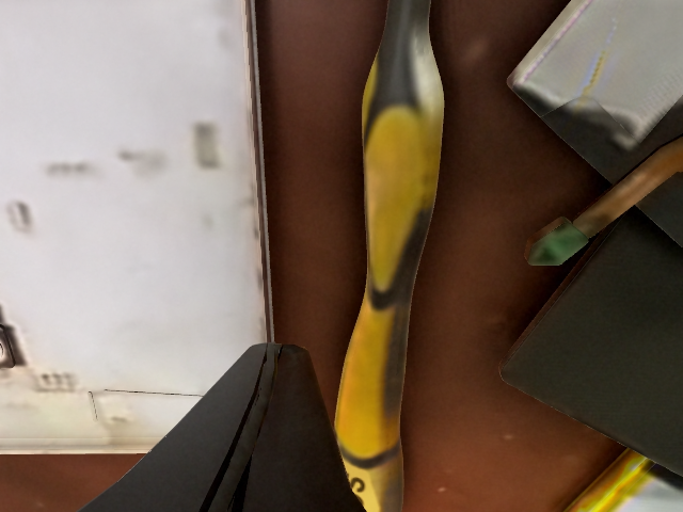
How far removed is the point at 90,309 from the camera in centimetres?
12.8

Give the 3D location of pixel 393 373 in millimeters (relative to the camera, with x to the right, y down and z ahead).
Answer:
(9, 21, 124)

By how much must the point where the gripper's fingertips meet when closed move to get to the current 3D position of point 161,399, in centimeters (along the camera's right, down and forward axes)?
(-2.7, 1.2, 5.2)

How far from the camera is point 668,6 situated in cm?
9.4

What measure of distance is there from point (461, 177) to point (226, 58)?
0.043m

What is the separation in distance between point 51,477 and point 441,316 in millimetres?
93

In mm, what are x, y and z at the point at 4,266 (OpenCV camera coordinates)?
(-60, 2, 123)

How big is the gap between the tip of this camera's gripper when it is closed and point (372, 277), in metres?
0.035

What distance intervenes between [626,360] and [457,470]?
0.047 meters

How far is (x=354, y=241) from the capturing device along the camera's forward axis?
12.4 centimetres

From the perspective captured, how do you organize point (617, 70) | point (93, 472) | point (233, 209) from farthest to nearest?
1. point (93, 472)
2. point (233, 209)
3. point (617, 70)

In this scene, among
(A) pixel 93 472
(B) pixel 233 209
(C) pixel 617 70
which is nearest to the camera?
(C) pixel 617 70

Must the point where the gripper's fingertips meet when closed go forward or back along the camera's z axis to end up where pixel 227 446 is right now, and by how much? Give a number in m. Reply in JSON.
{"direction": "back", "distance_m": 0.029}

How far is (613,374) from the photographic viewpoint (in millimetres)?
128

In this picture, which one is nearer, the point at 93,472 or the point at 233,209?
the point at 233,209

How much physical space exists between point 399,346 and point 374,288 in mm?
13

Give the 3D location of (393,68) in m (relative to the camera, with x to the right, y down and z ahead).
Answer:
(0.007, -0.026, 0.098)

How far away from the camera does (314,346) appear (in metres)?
0.135

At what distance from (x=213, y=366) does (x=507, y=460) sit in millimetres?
67

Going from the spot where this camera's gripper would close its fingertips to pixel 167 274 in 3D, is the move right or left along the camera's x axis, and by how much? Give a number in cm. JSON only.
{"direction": "left", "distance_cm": 2.3}

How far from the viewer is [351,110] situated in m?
0.112

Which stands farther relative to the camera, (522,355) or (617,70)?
(522,355)

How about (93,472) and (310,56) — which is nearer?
(310,56)

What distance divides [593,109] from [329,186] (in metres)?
0.044

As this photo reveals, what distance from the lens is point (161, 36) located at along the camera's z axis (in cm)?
10.4

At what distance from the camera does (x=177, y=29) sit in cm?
10.3

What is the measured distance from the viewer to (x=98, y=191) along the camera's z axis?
0.380 feet
